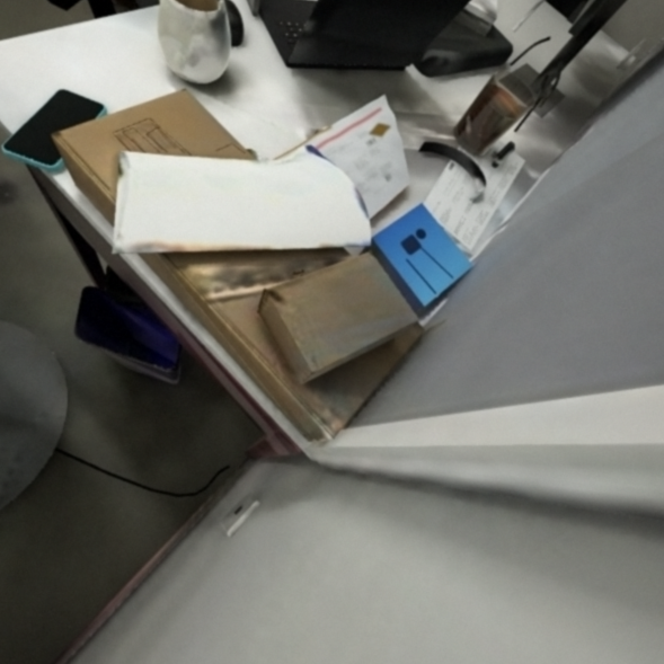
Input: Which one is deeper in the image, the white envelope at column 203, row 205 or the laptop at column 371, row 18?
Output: The laptop
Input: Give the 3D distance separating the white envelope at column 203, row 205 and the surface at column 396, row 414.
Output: About 280 mm
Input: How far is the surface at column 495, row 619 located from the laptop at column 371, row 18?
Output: About 780 mm
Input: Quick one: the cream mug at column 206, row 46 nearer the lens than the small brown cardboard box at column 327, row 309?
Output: Nope
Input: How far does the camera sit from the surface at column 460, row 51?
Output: About 776 mm
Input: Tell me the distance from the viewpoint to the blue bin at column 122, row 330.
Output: About 903 mm
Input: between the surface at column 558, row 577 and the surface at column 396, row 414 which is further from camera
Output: The surface at column 396, row 414
